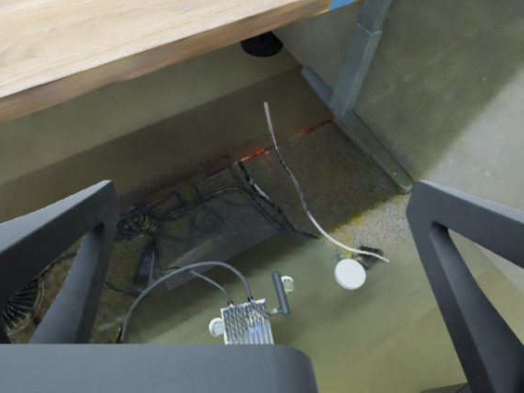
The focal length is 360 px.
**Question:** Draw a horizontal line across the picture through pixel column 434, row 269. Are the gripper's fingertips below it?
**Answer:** No

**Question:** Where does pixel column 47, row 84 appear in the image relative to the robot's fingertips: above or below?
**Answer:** Above

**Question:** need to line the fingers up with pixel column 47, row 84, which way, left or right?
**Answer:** Left

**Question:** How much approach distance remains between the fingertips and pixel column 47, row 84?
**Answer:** 170 mm

